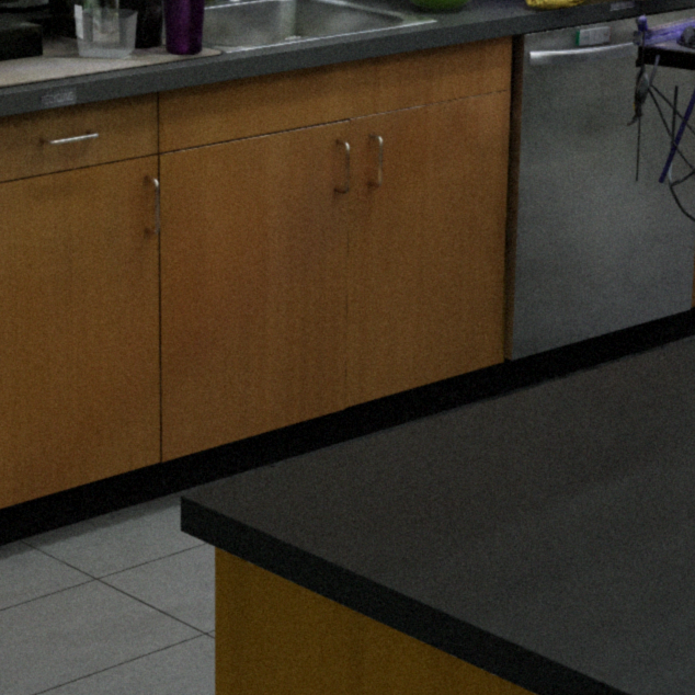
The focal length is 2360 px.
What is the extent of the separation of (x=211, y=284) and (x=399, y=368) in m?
0.564

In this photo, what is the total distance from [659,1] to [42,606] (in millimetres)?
1947

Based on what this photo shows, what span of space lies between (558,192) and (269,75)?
85.7 centimetres

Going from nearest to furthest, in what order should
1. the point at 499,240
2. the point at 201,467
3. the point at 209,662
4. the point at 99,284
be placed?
the point at 209,662, the point at 99,284, the point at 201,467, the point at 499,240

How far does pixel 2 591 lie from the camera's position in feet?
13.428

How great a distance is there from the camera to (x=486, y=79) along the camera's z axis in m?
4.750

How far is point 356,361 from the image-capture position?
184.52 inches

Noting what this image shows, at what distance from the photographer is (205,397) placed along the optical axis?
14.534 ft

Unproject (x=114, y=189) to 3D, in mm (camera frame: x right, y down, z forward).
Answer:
(-412, -280, 4165)

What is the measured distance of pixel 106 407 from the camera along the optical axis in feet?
14.018

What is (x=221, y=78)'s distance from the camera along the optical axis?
4243 millimetres

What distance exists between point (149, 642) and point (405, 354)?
109.0 cm

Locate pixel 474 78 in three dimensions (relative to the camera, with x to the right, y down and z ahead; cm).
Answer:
(25.4, -54.0, 472.5)

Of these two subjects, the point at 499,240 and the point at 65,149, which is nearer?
the point at 65,149

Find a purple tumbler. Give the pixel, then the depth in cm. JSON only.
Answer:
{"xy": [188, 19], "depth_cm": 422.9}

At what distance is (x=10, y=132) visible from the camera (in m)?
3.983

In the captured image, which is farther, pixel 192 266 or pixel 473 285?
pixel 473 285

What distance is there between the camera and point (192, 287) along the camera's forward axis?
4342mm

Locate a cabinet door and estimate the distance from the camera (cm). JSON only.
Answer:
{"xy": [289, 272], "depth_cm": 450.3}
